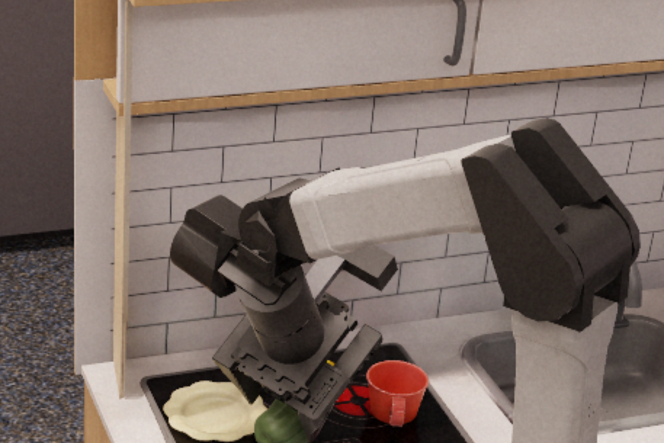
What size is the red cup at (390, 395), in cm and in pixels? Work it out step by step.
Actual size: about 6.4 cm
Opposite edges: (380, 421), (404, 361)
Size in the image = sqrt((404 - 380)^2 + (421 - 361)^2) = 65 px
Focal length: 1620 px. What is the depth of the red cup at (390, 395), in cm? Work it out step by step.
Depth = focal length * actual size / size in the image = 1620 * 6.4 / 65 = 159.5 cm
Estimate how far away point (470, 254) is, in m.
1.67
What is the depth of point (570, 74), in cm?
152.3
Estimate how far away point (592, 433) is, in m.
1.18
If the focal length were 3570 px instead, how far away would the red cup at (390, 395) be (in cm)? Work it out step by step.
Depth = focal length * actual size / size in the image = 3570 * 6.4 / 65 = 351.5 cm
